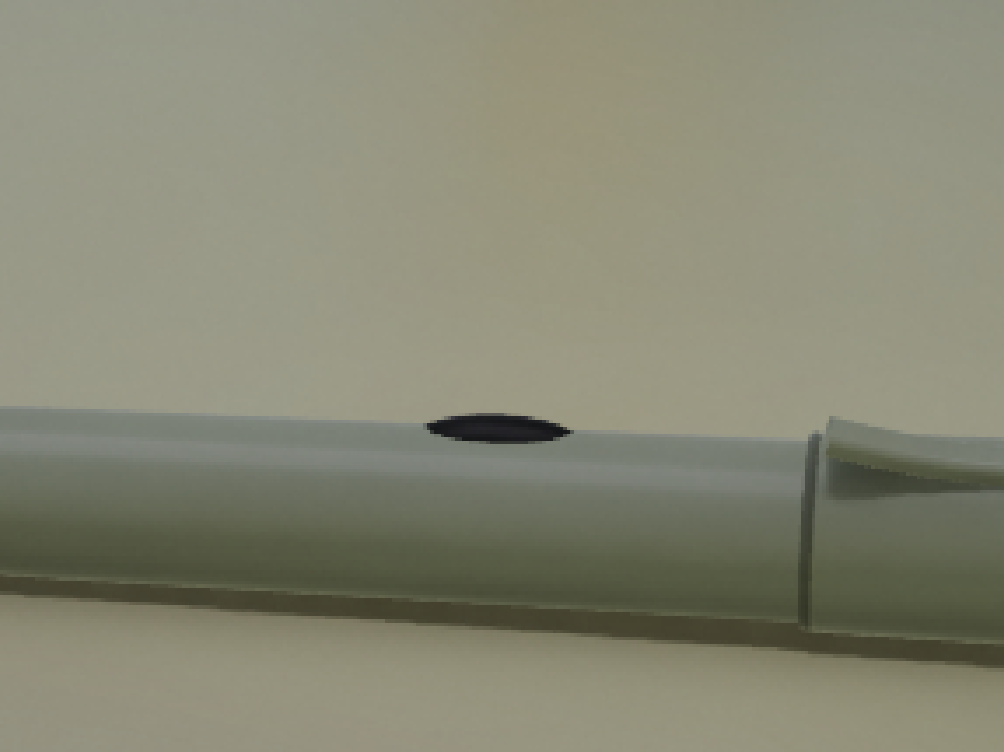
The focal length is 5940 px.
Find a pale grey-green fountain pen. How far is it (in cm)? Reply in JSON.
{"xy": [834, 547], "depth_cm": 38.7}
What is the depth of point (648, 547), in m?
0.389
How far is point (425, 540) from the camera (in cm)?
39.1
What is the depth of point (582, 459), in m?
0.391
